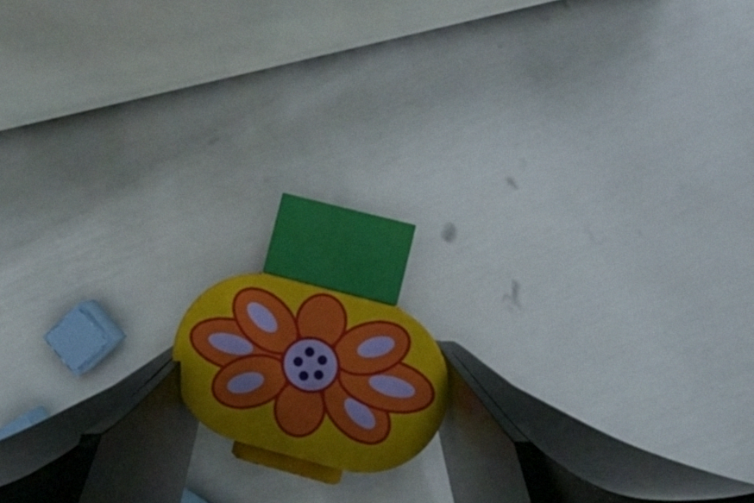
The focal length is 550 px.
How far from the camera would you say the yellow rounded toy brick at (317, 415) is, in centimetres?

about 12.5 cm

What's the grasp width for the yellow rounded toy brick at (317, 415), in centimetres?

about 4.3 cm

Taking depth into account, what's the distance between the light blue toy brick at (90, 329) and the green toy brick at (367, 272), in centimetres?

about 8.9 cm

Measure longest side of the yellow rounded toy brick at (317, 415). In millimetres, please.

about 63 mm

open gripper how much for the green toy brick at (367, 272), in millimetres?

about 19 mm

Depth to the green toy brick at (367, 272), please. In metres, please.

about 0.127 m

